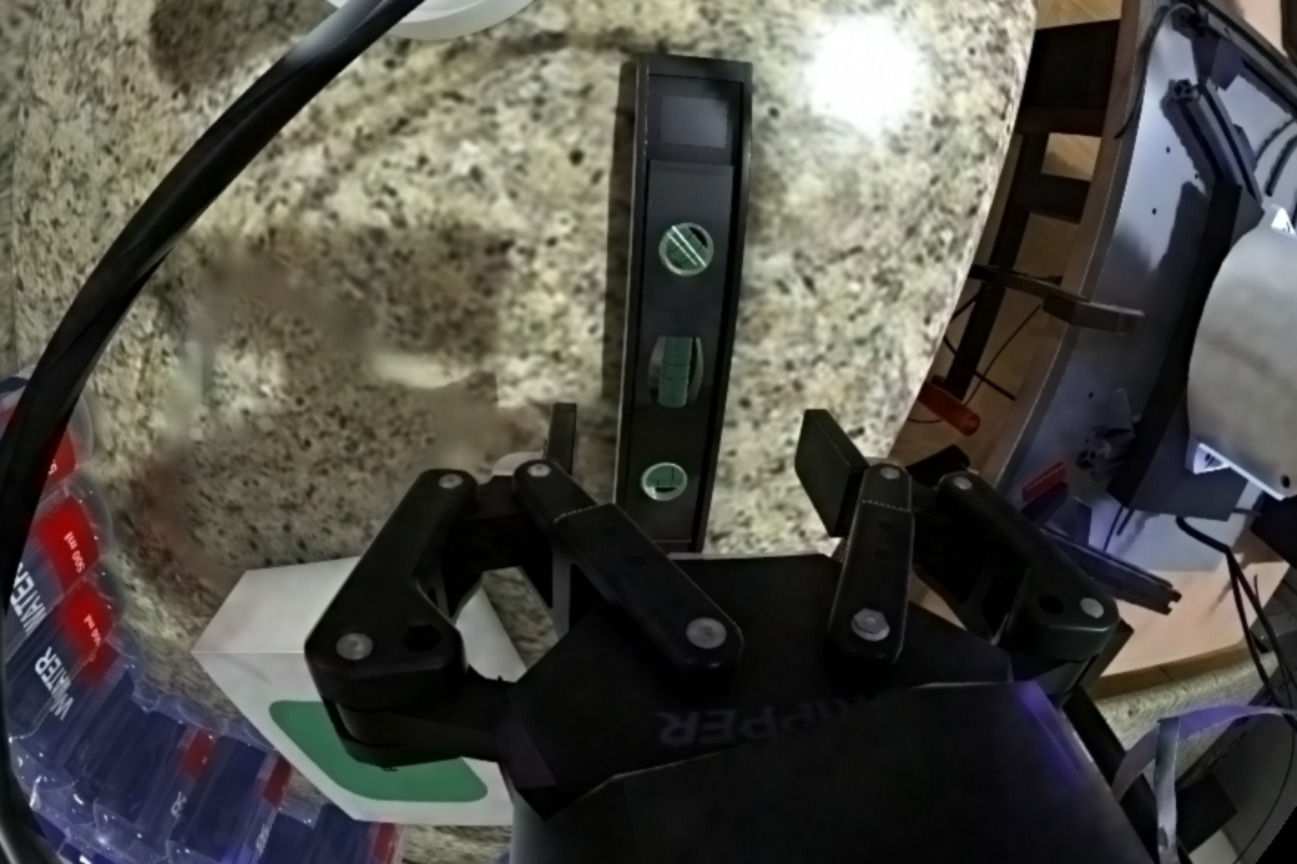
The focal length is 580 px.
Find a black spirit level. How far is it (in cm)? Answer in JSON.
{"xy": [696, 175], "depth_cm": 18.6}
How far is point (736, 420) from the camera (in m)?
0.233
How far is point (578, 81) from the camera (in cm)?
19.0
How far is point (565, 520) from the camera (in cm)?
9.8
